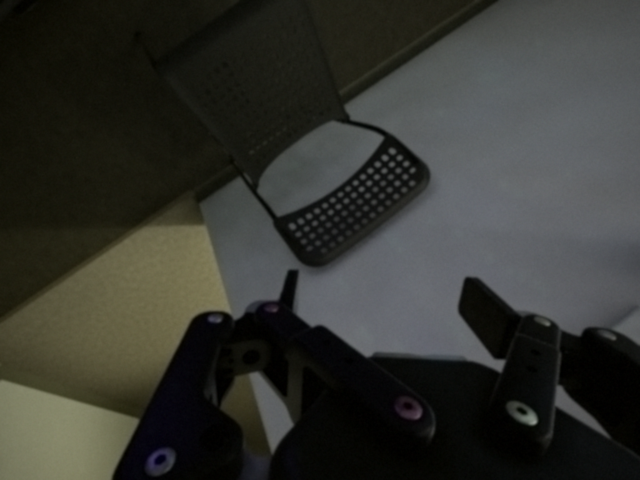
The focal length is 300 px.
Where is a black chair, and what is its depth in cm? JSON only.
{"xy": [210, 53], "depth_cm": 64.4}
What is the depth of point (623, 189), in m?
0.52
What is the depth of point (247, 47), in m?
1.04
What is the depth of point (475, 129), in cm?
78.8
